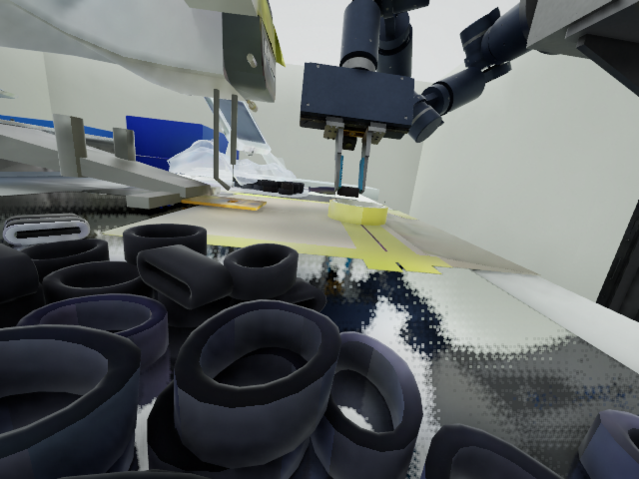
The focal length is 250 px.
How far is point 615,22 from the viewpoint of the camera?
36.0cm

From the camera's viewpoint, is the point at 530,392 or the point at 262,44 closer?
the point at 530,392

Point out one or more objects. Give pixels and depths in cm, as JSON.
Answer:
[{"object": "dark ring", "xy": [248, 440], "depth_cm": 4.0}]

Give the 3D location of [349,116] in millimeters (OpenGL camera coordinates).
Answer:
(42, 171, -354)

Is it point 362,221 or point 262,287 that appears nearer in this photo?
point 262,287

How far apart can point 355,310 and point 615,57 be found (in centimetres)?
62.0

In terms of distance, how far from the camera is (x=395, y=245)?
25.1 cm

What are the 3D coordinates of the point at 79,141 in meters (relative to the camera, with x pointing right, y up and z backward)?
(-0.294, 0.120, -0.311)

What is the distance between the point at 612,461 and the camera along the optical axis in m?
0.054

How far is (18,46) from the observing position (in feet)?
1.116

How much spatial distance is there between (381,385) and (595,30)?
2.013ft

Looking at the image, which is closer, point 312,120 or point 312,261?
point 312,261

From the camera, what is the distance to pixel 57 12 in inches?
9.03

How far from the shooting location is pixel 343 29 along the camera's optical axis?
37.9 centimetres

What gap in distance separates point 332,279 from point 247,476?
0.114 meters

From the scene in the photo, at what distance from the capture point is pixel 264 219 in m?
0.311

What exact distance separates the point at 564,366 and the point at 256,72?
332mm

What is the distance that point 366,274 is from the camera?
168 millimetres
